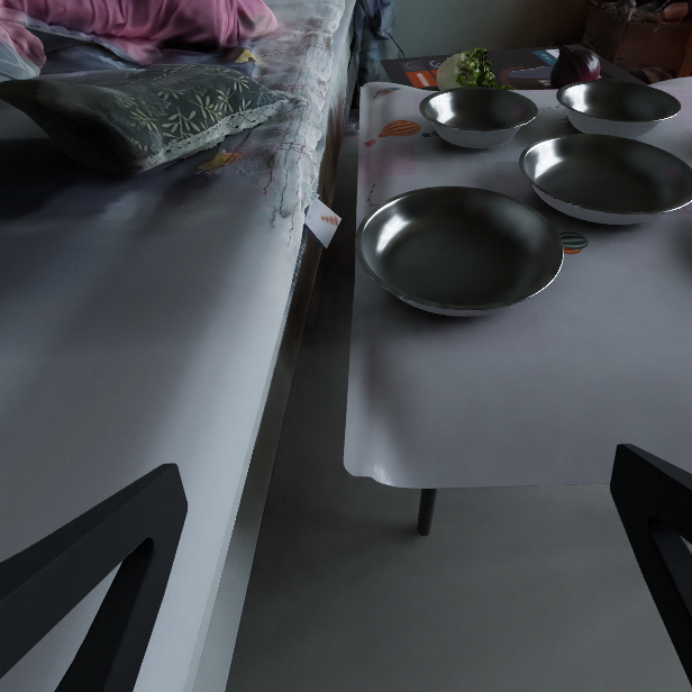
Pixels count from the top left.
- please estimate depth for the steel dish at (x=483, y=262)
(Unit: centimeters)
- The depth is 41.9 centimeters.
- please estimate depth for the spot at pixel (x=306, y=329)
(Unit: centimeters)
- The depth is 102.4 centimeters.
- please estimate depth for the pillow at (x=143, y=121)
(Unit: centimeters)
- The depth is 46.3 centimeters.
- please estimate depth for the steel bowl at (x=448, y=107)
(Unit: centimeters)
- The depth is 62.1 centimeters.
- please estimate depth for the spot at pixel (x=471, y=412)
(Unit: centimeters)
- The depth is 33.5 centimeters.
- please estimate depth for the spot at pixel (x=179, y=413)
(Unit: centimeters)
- The depth is 26.7 centimeters.
